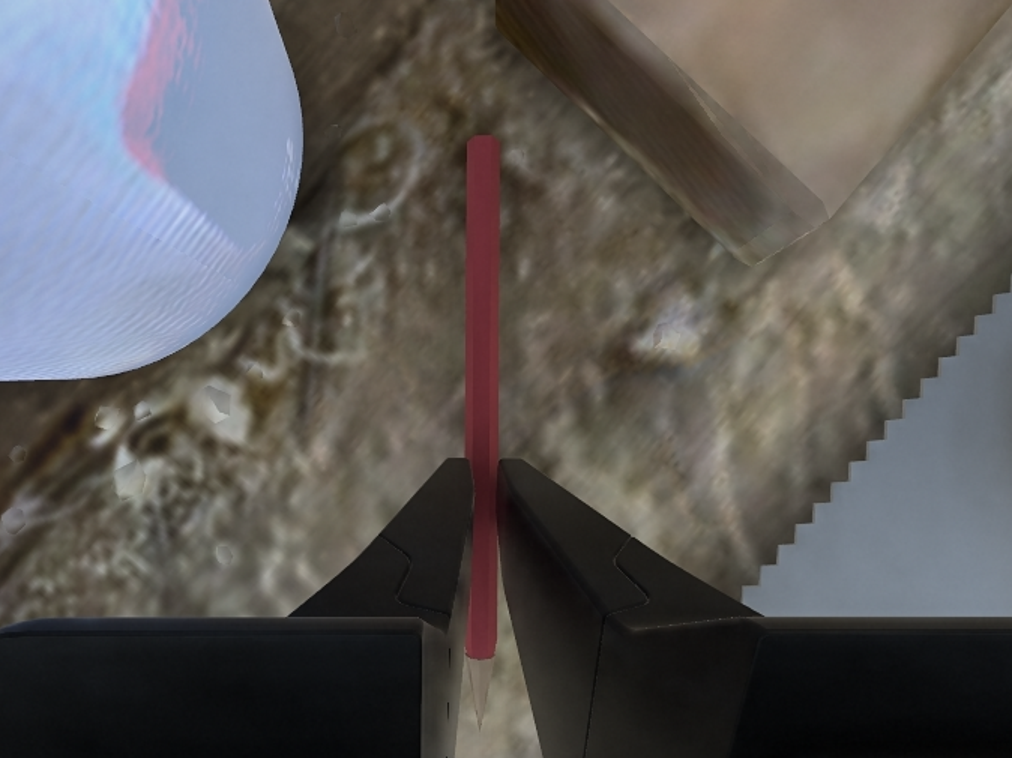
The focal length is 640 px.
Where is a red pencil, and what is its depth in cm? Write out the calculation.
Position in the image: (478, 635)
Edges: (480, 732), (483, 135)
Size in pixels = √((483 - 480)² + (732 - 135)²) = 597 px
True size ≈ 10.5 cm
Distance from the camera = focal length · true size / size in pixels = 640 · 10.5 / 597 = 11.3 cm
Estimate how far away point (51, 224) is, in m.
0.067
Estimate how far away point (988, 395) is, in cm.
10.9
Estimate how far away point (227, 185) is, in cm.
9.6
